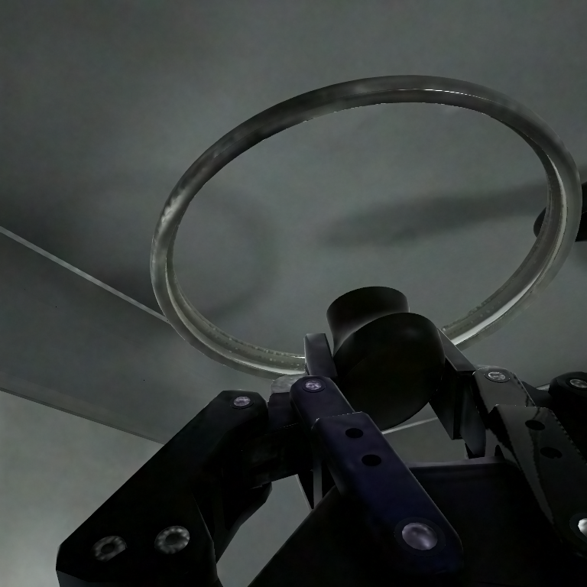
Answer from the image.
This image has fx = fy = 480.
Which is nearer to us in this shot, the spot at (132,389) or the spot at (219,21)? -> The spot at (219,21)
depth from camera for the spot at (506,562)
Measure in centimeters. -> 7.3 centimeters
depth of the spot at (515,125)
Measure in centimeters. -> 13.1 centimeters
